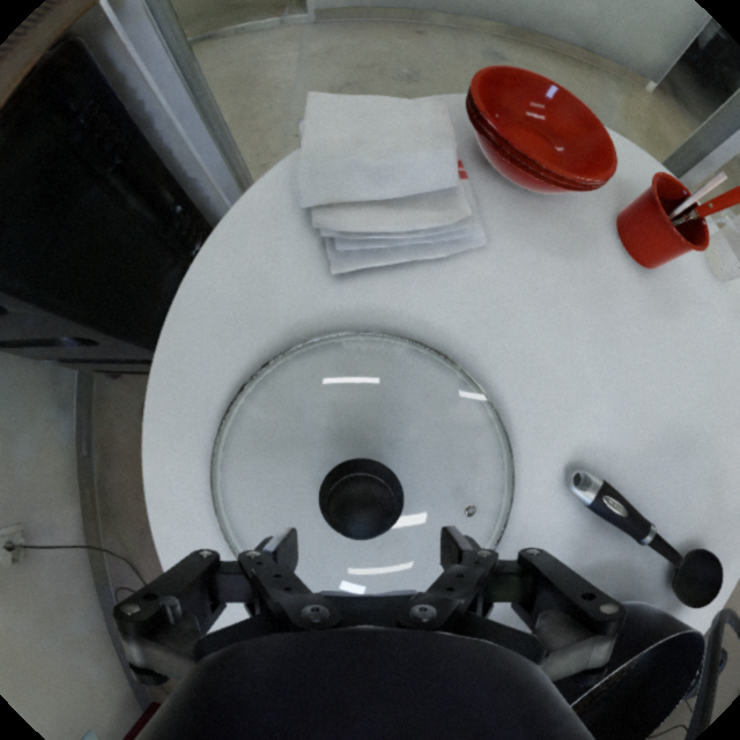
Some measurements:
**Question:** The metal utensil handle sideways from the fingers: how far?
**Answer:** 35.1 centimetres to the right

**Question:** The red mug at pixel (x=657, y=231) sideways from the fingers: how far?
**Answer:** 28.4 centimetres to the right

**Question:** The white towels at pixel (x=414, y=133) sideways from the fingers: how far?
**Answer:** 3.9 centimetres to the right

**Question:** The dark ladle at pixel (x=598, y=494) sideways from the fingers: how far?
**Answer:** 20.0 centimetres to the right

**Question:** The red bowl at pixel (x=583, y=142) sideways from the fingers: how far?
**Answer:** 23.2 centimetres to the right

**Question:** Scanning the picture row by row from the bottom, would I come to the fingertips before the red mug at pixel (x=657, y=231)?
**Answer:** yes

